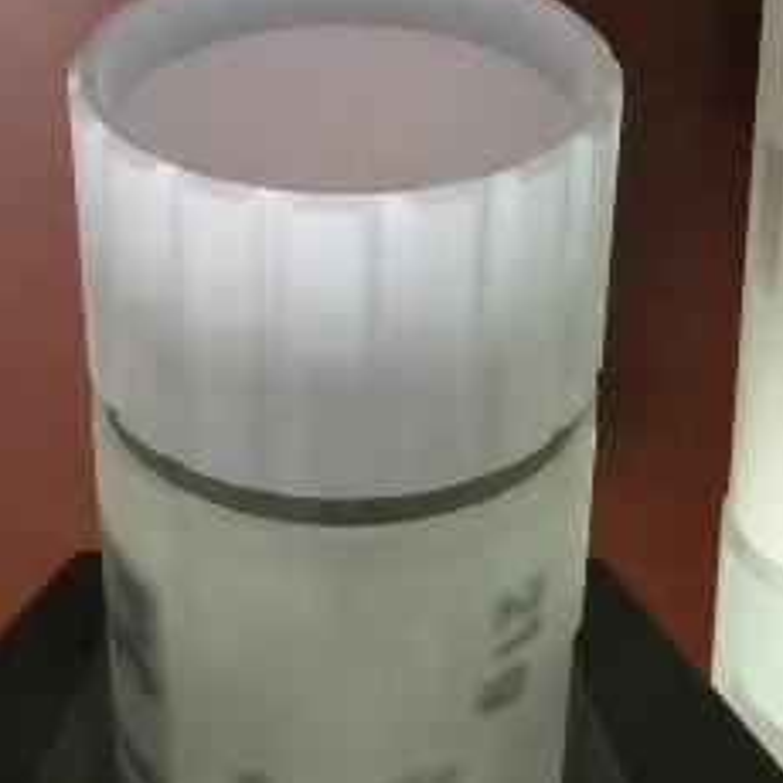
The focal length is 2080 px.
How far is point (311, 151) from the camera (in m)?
0.089
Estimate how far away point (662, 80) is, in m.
0.175
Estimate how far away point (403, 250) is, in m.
0.080
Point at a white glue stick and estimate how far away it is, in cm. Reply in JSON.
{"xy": [338, 525], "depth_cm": 8.8}
